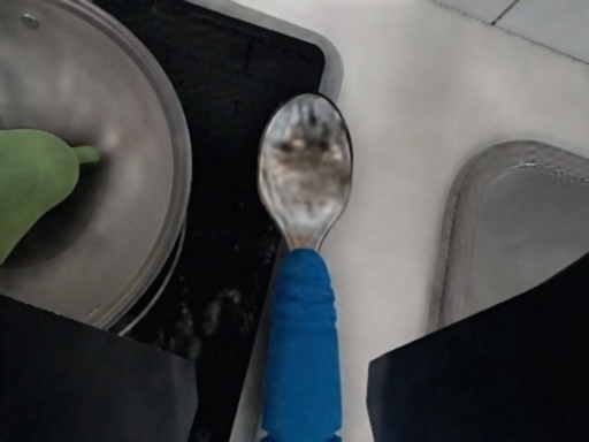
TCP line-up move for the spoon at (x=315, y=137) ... Right: 1.0cm; up: 4.6cm.
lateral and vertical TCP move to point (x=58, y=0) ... Left: 5.4cm; up: 8.1cm.
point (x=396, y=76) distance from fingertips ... 12.0cm.
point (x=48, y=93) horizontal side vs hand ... Left.
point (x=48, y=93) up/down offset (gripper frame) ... Up: 5.9cm.
